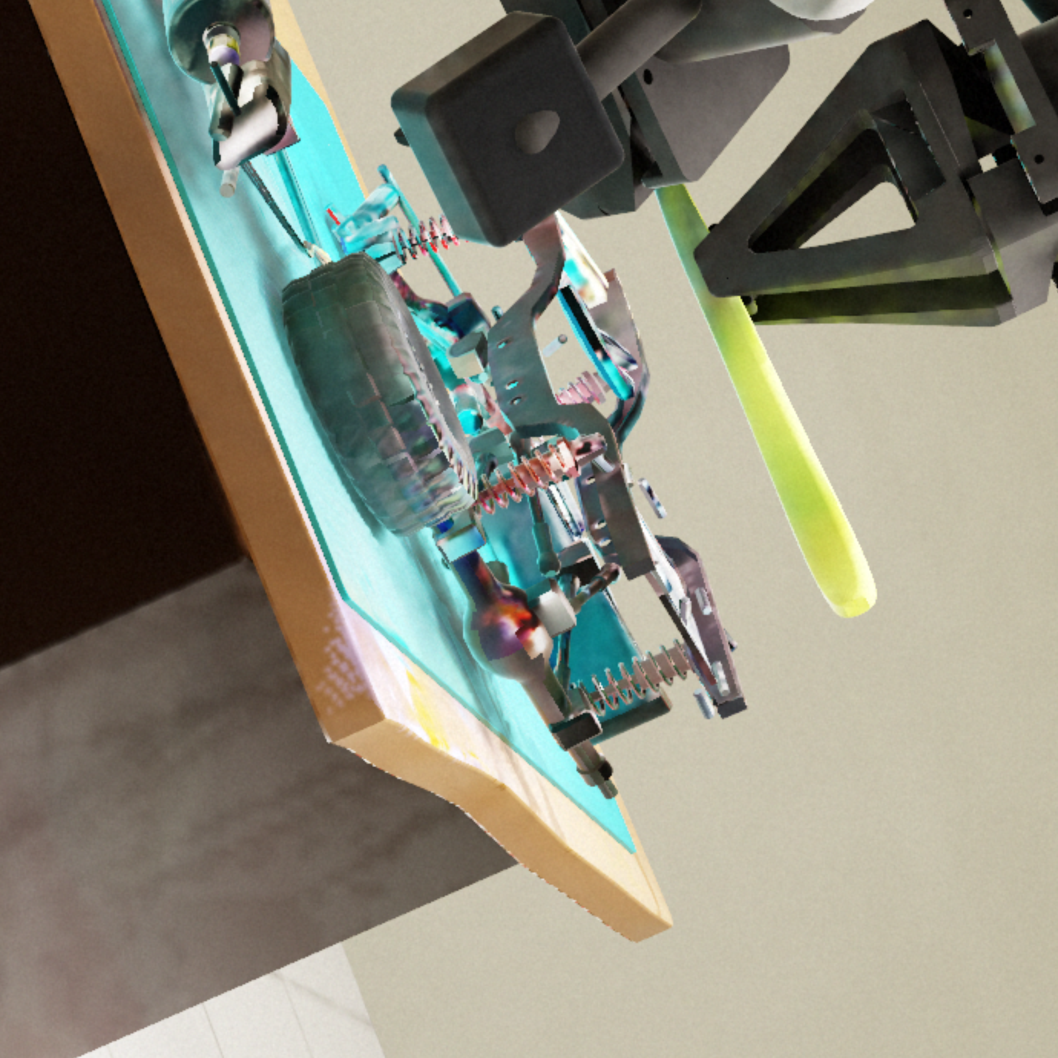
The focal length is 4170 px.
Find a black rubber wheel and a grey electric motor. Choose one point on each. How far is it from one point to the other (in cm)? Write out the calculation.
Black rubber wheel: pixel (391, 425), depth ≈ 108.8 cm
Grey electric motor: pixel (226, 2), depth ≈ 112.5 cm
Gap in the image plane ≈ 12.2 cm
Depth gap = 112.5 - 108.8 = 3.7 cm
Straight-line distance = √(gap in the image plane² + depth gap²) = √(12.2² + 3.7²) = 12.7 cm
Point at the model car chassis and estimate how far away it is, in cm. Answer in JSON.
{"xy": [508, 623], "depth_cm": 117.6}
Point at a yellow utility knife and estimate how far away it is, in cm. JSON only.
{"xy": [795, 454], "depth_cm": 111.2}
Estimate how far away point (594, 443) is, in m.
1.174
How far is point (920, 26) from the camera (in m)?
1.116
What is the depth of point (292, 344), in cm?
109.9
